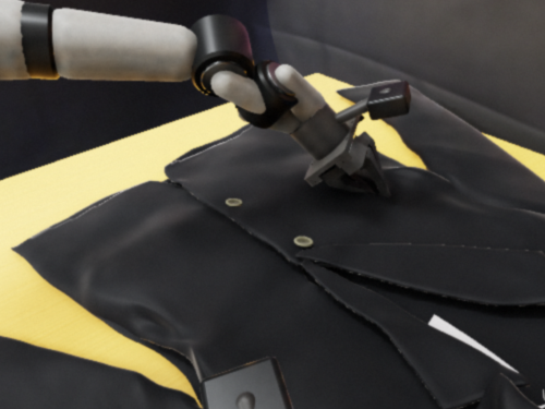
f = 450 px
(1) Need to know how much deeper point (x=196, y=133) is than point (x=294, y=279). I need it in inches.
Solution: Approx. 13.1 in
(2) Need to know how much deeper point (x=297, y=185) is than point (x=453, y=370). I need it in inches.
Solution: Approx. 9.1 in
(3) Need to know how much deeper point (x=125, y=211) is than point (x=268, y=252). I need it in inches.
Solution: Approx. 4.0 in
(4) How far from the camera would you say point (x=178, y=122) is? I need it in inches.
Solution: Approx. 33.7 in
